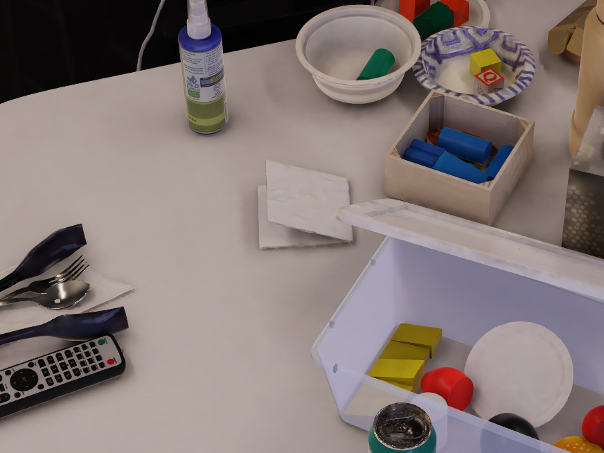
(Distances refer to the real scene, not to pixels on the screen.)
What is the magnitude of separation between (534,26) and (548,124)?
0.19m

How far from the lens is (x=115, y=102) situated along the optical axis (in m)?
2.06

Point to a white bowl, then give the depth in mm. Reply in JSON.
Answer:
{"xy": [336, 36], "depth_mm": 2097}

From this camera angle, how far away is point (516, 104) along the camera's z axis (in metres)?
2.04

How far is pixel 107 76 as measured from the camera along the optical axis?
128.79 inches

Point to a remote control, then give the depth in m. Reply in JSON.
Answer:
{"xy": [80, 367], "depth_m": 1.734}

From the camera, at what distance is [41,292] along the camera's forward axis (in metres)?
1.83

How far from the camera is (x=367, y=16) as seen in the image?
2.09 metres

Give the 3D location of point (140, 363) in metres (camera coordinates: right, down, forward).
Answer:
(-0.171, 0.146, 1.763)

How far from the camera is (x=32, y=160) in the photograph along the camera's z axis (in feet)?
6.54

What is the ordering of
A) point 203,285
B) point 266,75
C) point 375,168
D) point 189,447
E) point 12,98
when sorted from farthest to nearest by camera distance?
point 12,98
point 266,75
point 375,168
point 203,285
point 189,447

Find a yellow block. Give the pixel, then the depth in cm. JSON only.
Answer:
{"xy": [400, 375], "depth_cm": 170.7}

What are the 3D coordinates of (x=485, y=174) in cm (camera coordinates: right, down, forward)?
(20.8, -5.8, 187.6)

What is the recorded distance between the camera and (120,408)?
1722 millimetres

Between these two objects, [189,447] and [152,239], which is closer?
[189,447]

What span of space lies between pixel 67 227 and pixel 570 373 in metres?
0.57

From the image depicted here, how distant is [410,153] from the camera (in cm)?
192.5

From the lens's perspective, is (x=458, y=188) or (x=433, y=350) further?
(x=458, y=188)

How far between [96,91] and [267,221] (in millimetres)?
326

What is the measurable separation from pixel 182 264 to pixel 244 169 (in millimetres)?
167
